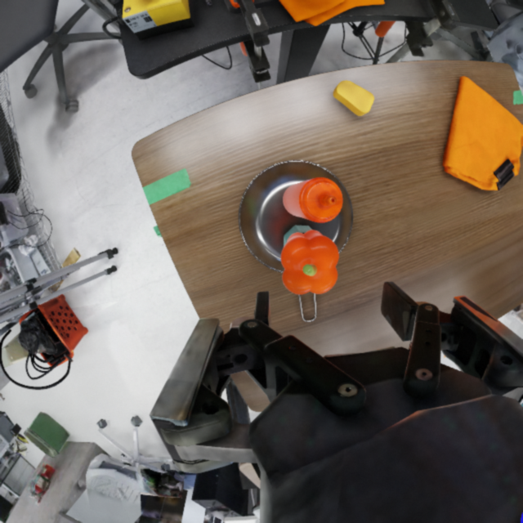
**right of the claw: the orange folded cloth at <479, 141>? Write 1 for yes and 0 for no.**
1

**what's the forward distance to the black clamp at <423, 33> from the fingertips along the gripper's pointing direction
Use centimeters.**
The fingertips would draw even with the black clamp at <423, 33> after a forward move of 17.4 cm.

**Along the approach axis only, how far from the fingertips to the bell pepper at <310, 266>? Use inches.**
Counting only the direction the gripper points, the bell pepper at <310, 266> is ahead of the jaw tips by 0.5 in.

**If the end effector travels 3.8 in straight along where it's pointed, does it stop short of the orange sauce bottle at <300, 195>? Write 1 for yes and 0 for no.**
0

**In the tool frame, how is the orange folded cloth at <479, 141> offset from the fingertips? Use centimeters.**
The hand-frame displacement from the fingertips to the orange folded cloth at <479, 141> is 25.1 cm right, 15.5 cm up and 13.6 cm forward.

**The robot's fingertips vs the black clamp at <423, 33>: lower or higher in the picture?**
The robot's fingertips are lower in the picture.

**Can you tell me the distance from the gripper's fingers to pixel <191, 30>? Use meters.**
From the fingertips, the distance to pixel <191, 30> comes to 0.333 m.

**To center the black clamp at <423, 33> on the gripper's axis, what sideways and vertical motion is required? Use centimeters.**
To center the black clamp at <423, 33> on the tool axis, the gripper moves 19.5 cm right and 32.9 cm up.

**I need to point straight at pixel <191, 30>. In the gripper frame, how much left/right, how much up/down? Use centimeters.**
Aligning the claw with pixel <191, 30> in the gripper's frame takes 13.1 cm left and 27.2 cm up.

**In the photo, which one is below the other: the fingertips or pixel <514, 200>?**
In the photo, the fingertips are below pixel <514, 200>.

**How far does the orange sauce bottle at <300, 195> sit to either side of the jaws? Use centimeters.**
Laterally, the orange sauce bottle at <300, 195> lies away from the gripper tips by 1.5 cm left.

